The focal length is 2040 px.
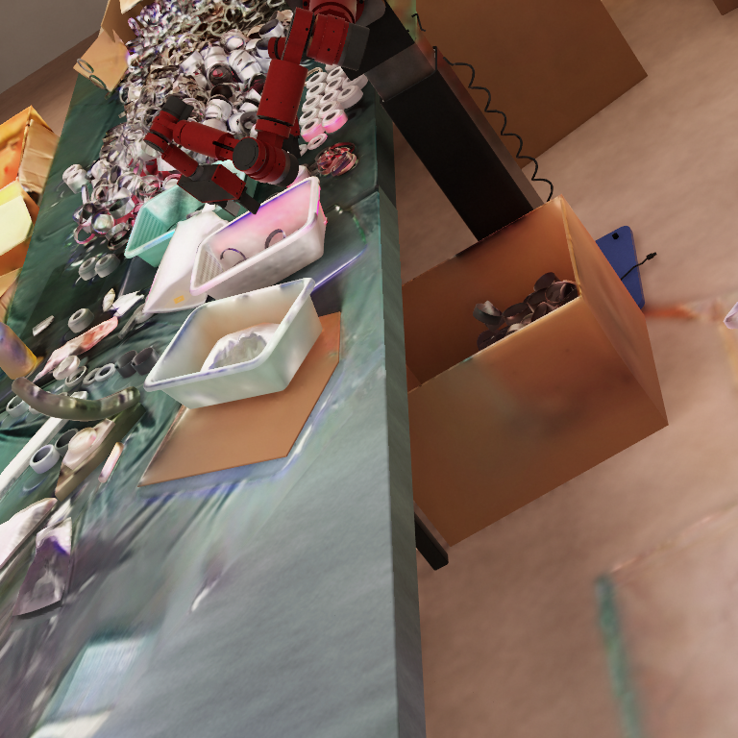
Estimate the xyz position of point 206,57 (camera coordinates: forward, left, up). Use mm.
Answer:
(5810, 464, 888)

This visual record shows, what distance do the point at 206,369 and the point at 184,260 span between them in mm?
715

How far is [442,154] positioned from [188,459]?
1154 millimetres

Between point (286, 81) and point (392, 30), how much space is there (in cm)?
43.1

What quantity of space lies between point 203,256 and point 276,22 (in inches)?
50.03

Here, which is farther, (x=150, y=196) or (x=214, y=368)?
(x=150, y=196)

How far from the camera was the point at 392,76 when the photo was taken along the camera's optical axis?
4.91 metres

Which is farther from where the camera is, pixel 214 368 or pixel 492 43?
pixel 492 43

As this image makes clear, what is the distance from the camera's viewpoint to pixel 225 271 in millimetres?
4686

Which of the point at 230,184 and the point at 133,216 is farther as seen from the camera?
the point at 133,216

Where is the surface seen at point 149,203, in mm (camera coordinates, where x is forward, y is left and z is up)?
(5406, 582, 439)

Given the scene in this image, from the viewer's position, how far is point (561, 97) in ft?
19.87

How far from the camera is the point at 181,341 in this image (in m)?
4.52

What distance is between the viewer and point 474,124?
4.97 m

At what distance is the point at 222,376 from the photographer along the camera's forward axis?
425.8 cm

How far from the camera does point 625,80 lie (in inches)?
239.44

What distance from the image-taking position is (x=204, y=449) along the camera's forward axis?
14.081 ft
